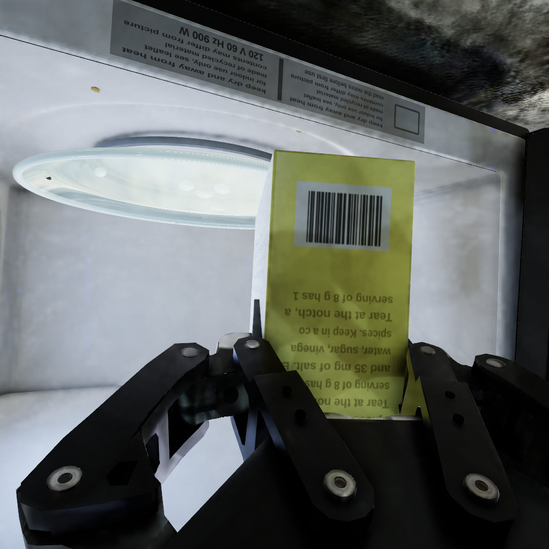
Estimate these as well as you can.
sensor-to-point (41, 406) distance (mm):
345
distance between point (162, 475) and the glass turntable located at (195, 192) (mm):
251
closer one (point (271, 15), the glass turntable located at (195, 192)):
point (271, 15)
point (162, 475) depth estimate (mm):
96
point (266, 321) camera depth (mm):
123
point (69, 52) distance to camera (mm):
136
